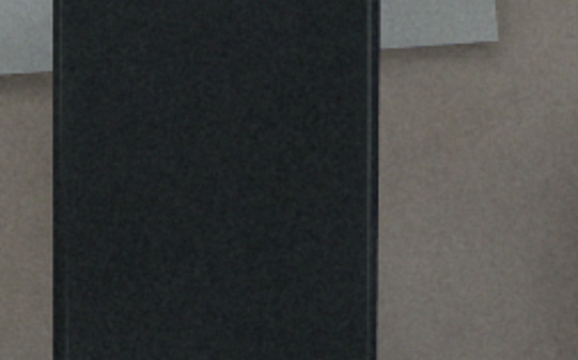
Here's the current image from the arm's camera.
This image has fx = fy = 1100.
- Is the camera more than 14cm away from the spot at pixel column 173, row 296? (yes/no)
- no
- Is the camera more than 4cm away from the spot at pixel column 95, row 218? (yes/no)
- yes
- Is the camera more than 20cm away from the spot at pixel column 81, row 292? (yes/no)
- no
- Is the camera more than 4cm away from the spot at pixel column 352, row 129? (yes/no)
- yes
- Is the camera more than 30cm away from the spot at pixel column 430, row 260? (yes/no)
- no
